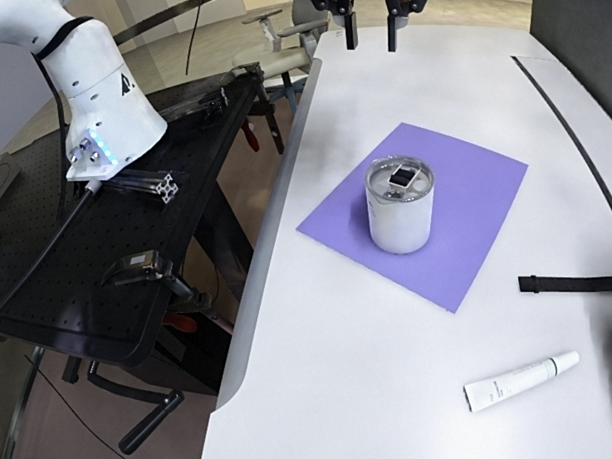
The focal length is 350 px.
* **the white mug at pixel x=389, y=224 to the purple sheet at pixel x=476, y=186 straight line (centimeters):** 20
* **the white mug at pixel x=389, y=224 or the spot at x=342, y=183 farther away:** spot at x=342, y=183
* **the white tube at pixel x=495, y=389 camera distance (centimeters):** 30
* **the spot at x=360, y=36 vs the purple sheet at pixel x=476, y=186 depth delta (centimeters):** 55
